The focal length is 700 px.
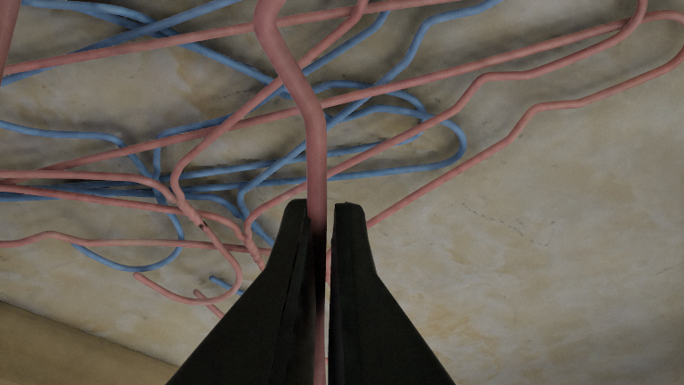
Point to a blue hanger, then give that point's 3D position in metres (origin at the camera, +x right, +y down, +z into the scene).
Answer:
(384,170), at (0.022, -0.012, 0.368)

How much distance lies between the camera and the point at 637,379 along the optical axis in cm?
55.5

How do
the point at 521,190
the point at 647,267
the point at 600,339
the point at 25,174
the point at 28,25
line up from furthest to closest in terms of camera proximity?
the point at 600,339 → the point at 647,267 → the point at 521,190 → the point at 25,174 → the point at 28,25

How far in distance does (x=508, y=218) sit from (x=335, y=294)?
293 mm

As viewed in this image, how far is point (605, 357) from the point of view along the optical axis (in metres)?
0.529

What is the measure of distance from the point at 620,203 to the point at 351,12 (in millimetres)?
210

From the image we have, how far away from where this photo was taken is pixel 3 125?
330 mm

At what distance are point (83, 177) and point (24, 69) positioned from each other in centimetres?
6.4

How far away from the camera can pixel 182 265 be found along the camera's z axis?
0.440 meters

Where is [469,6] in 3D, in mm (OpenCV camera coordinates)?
(54, -79, 295)

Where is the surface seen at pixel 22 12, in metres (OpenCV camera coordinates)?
(-0.139, -0.079, 0.304)

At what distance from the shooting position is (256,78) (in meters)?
0.319

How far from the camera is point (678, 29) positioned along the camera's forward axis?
1.024 ft

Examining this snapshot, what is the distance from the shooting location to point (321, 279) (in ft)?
0.497

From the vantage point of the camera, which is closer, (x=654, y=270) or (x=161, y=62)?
(x=161, y=62)

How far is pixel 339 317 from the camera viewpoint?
120 mm

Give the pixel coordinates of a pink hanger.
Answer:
[273, 46]

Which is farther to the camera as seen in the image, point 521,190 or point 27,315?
point 27,315

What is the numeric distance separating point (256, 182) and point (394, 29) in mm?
111
